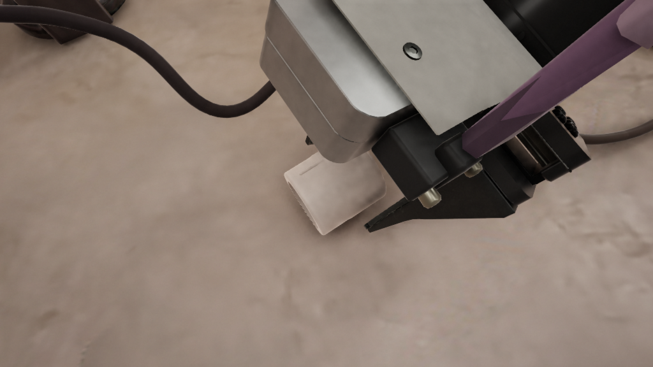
[request] distance camera the spot at [136, 150]
[reply] about 23.5 cm
[request] Report the depth value at the white pipe fitting near [356, 179].
[reply] about 17.5 cm
[request] dist the spot at [430, 356] to the white pipe fitting near [356, 179]?
[reply] about 10.1 cm
[request] How far is the spot at [8, 90] from where the picture was taken?
[reply] about 26.1 cm
[request] What distance is there between the spot at [639, 159] and the spot at [8, 90]?
[reply] about 44.6 cm
[request] How far away from the viewer does the spot at [578, 39] sit?
[reply] about 5.0 cm
[request] Distance from the spot at [492, 304] to the spot at [97, 117]?
[reply] about 28.8 cm
